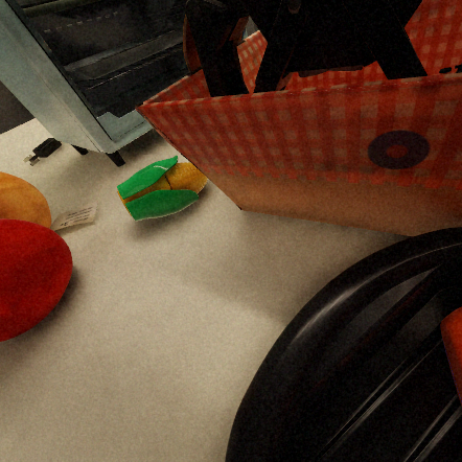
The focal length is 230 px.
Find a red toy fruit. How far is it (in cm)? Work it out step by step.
Position in the image: (6, 268)
Opposite edges: (0, 218), (0, 341)
Size in pixels = 341 - 218 = 123 px
Real size ≈ 7.8 cm
Depth = focal length × real size / size in pixels = 230 × 7.8 / 123 = 14.6 cm
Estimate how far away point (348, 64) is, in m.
0.107
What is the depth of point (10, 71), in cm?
26.2
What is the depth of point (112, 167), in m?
0.324
